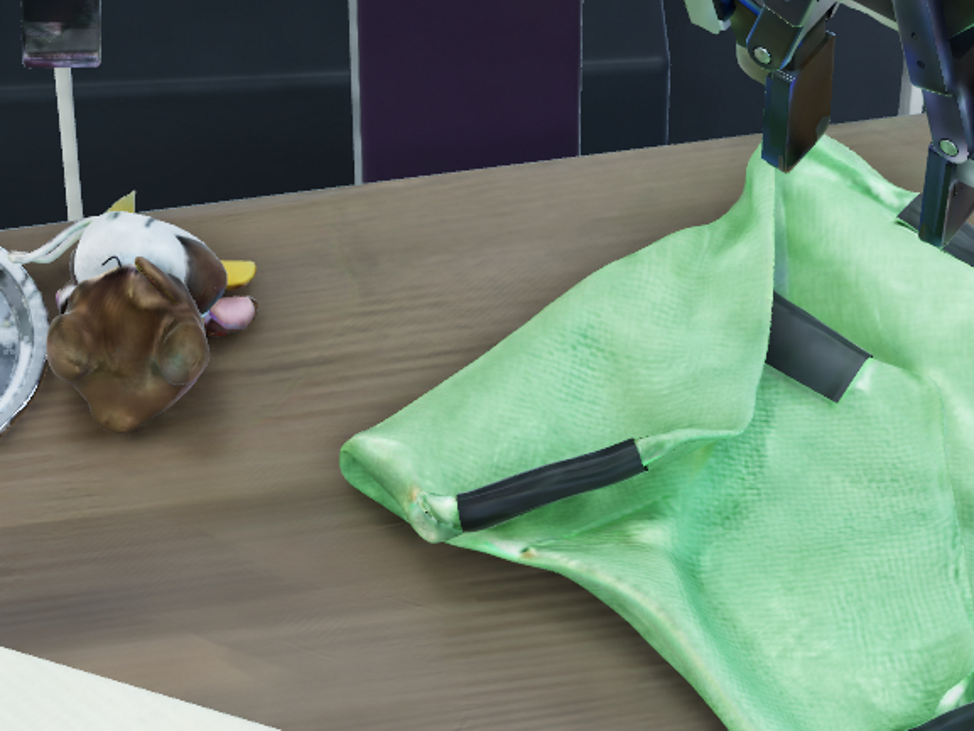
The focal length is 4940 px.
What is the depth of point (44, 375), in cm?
135.2
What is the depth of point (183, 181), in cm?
207.6
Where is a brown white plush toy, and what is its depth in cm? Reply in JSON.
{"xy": [130, 340], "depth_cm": 132.8}
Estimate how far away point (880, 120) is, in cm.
142.6
